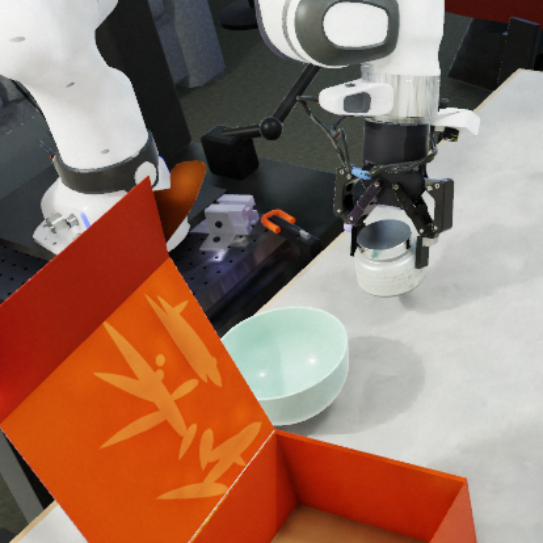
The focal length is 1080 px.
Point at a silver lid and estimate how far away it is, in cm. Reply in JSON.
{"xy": [391, 236], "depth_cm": 123.4}
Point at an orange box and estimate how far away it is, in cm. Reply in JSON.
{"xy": [148, 454], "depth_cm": 89.1}
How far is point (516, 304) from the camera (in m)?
1.263
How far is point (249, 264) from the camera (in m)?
1.442
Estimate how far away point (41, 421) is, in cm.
81.1
